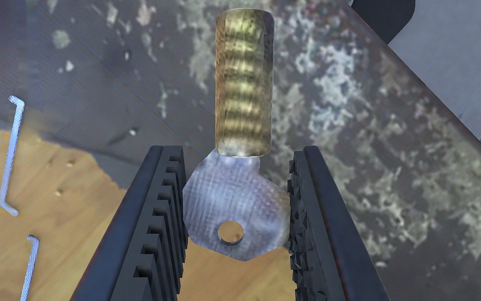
my fingertips and the tension wrench at pixel (15,128): how far apart?
7.9 inches.
